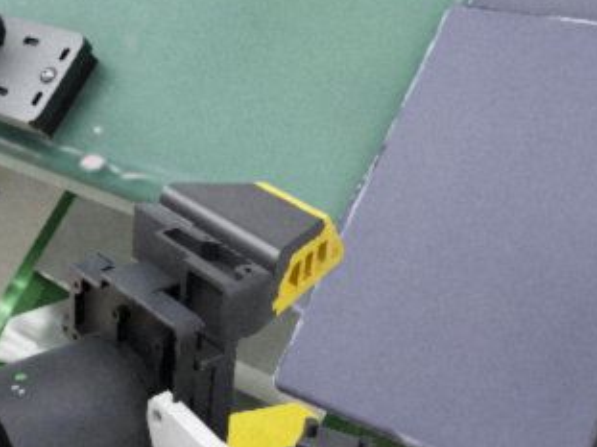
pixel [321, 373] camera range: 0.45m
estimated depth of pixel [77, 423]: 0.27m
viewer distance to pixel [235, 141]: 0.55m
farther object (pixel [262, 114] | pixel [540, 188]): pixel [262, 114]
